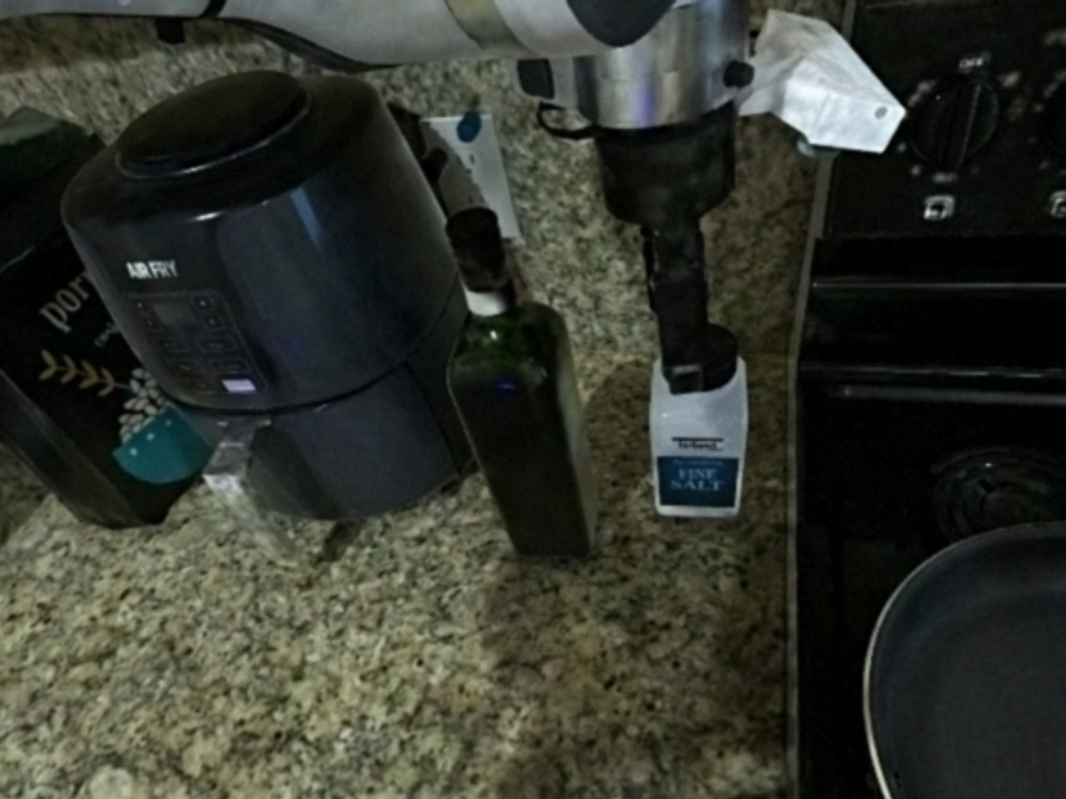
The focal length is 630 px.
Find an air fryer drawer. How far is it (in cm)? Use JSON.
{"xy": [324, 453], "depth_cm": 53.7}
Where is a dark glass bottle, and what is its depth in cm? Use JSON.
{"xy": [525, 432], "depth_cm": 43.0}
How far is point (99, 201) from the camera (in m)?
0.42
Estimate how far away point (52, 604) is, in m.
0.62
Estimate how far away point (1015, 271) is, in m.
0.48
